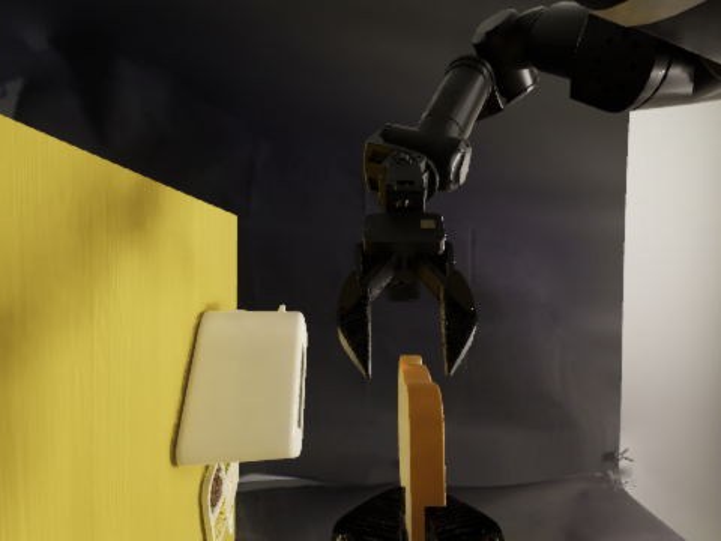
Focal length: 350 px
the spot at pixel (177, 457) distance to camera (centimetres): 50.3
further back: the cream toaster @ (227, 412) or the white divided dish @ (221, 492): white divided dish
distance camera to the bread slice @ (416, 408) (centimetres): 15.3
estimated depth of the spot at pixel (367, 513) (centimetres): 14.6
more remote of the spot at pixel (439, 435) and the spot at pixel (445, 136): spot at pixel (445, 136)
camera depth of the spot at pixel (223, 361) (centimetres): 55.4
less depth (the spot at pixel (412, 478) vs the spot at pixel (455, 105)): spot at pixel (412, 478)
